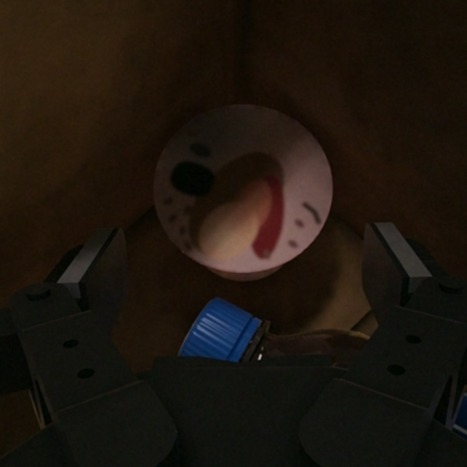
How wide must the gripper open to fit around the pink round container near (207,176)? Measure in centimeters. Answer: That'd be about 6.1 cm.
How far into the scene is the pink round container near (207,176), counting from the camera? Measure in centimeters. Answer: Roughly 17.6 cm.
